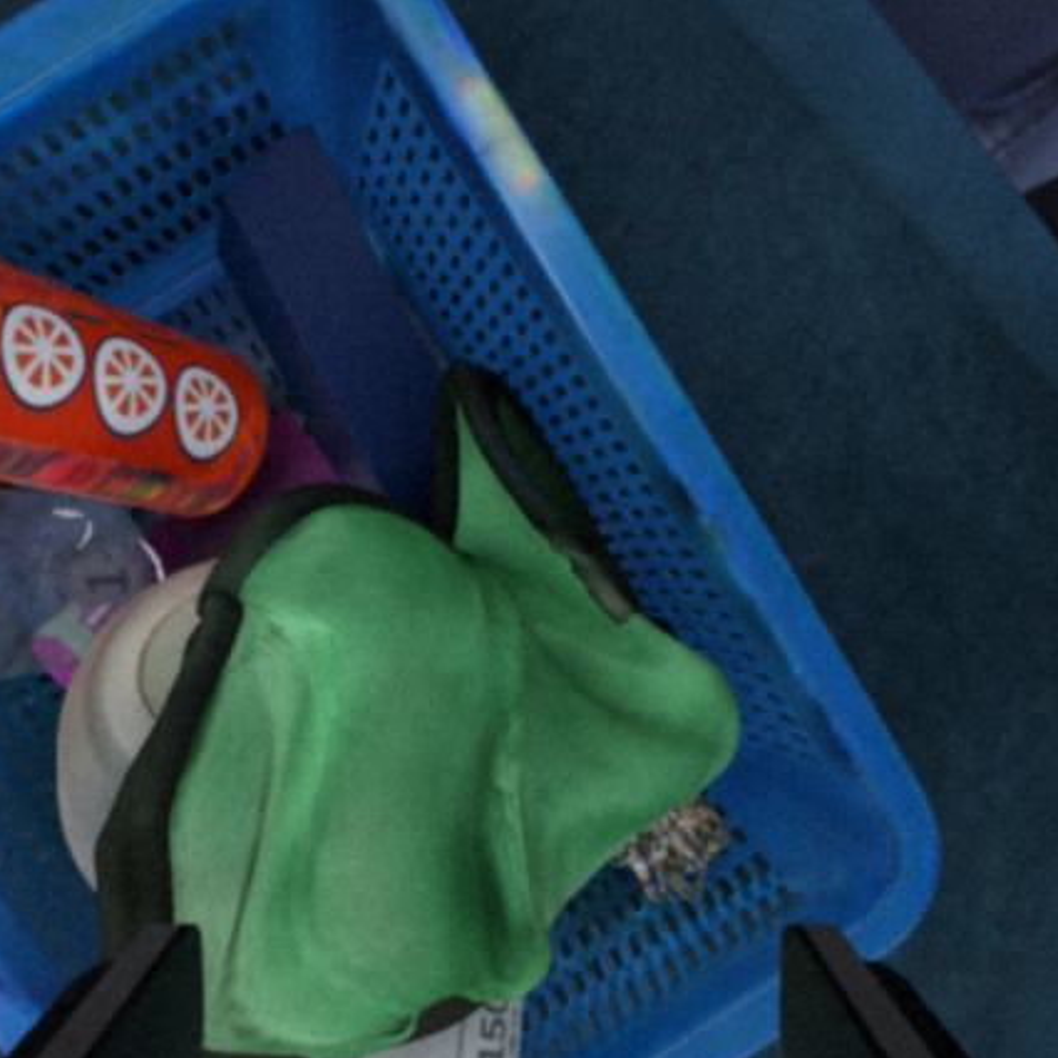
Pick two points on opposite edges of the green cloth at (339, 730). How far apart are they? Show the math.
Physical size ~ 13.5 cm
Edge pixels: (213, 567), (536, 984)
Apparent size = sqrt((536 - 213)**2 + (984 - 567)**2) = 527 px
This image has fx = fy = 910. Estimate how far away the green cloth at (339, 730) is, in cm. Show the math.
Distance from the camera = focal length * physical size / apparent size = 910 * 13.5 / 527 = 23.3 cm
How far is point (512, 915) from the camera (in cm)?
23.4
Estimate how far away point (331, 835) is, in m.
0.206
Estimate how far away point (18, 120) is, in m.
0.242
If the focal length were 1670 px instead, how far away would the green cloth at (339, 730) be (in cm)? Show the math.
Distance from the camera = focal length * physical size / apparent size = 1670 * 13.5 / 527 = 42.8 cm
